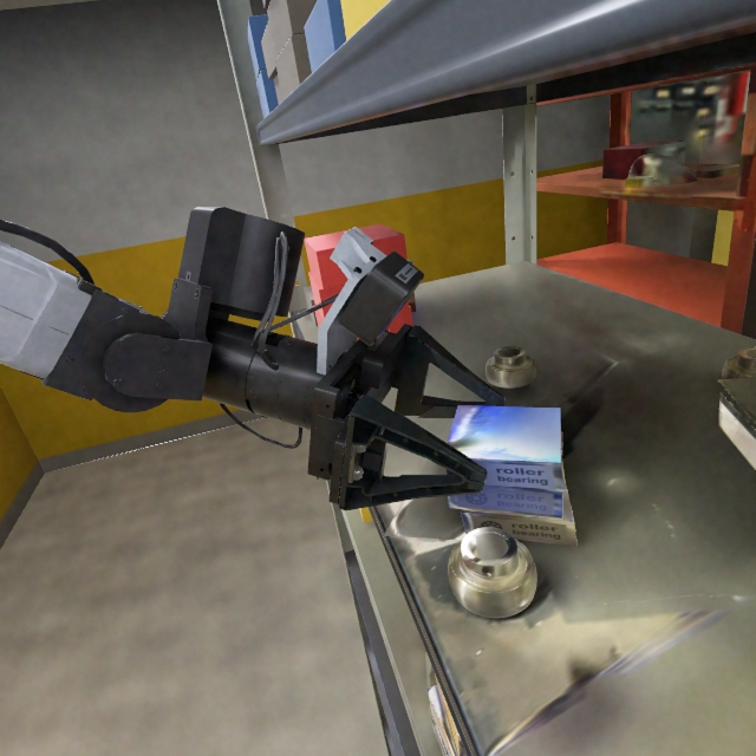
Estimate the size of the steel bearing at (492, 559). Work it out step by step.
Real span ≈ 4.6 cm
Edge pixels: (492, 526), (492, 617)
Apparent span = 617 − 526 = 91 px
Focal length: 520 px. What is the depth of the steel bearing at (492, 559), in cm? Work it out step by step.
Distance = focal length × real span / apparent span = 520 × 4.6 / 91 = 26.3 cm
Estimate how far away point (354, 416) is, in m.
0.266
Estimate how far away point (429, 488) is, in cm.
29.1
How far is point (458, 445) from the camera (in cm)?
31.0
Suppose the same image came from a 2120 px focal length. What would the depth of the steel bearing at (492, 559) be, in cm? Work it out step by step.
Distance = focal length × real span / apparent span = 2120 × 4.6 / 91 = 107.2 cm
